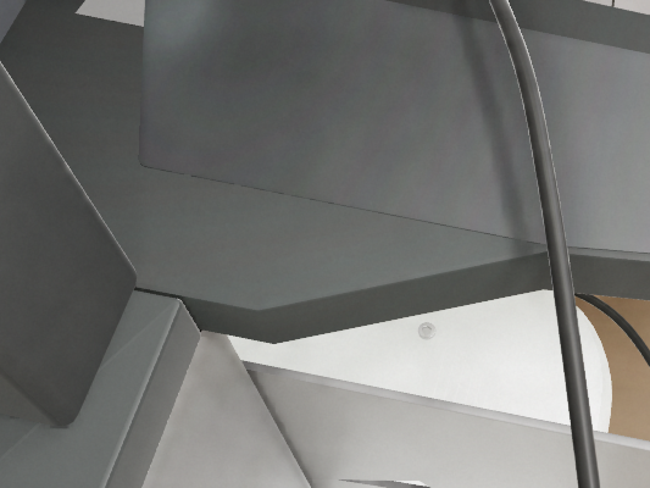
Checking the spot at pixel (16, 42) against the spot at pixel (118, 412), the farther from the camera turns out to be the spot at pixel (16, 42).
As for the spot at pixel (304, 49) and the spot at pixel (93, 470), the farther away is the spot at pixel (304, 49).
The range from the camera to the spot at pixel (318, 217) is two hundred eighteen millimetres.
